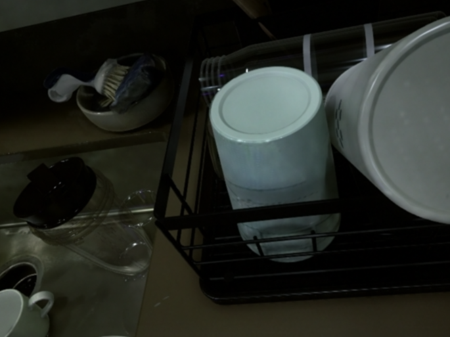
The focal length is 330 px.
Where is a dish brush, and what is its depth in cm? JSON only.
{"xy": [69, 75], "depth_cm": 46.3}
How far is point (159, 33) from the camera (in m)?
0.50
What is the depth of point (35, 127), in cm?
50.8
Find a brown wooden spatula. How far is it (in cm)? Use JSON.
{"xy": [254, 10], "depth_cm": 33.1}
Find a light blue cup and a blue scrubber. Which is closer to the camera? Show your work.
Light blue cup: at (255, 144), depth ≈ 18.2 cm
Blue scrubber: at (144, 79), depth ≈ 37.9 cm
Comparison: 18.2 < 37.9
Closer to the camera: light blue cup
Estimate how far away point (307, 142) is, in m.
0.19
